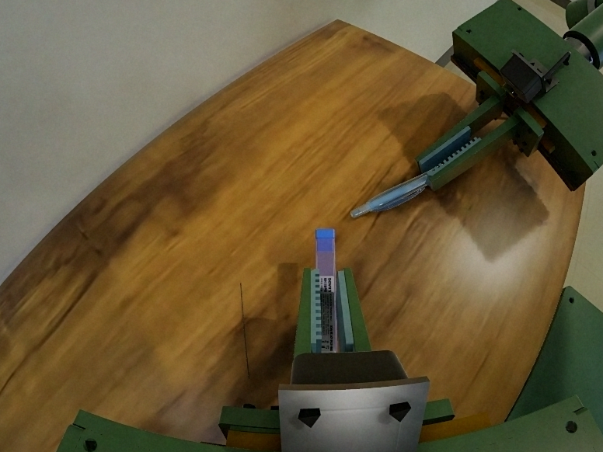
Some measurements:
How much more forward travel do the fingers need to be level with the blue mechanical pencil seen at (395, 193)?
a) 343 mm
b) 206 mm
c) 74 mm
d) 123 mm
c)
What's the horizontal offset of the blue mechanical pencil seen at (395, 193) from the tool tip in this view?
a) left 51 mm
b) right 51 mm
b)
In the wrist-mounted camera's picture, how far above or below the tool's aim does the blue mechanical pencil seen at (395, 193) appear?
Up 18 mm
